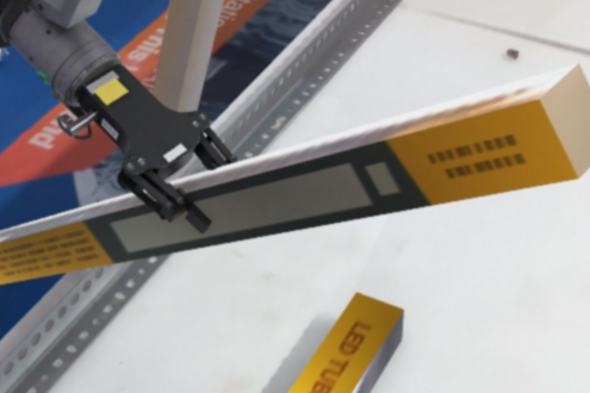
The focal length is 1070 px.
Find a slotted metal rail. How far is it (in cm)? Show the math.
Position in the image: (24, 379)
Endpoints: (26, 334), (66, 373)
Size in pixels = sqrt((66 - 26)**2 + (373 - 334)**2) = 56 px
Physical size ~ 5.1 cm
Depth = focal length * physical size / size in pixels = 1070 * 5.1 / 56 = 97.4 cm
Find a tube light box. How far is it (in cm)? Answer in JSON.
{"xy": [331, 378], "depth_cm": 91.6}
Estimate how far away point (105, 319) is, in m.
1.03
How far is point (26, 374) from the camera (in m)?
0.98
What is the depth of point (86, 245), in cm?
99.3
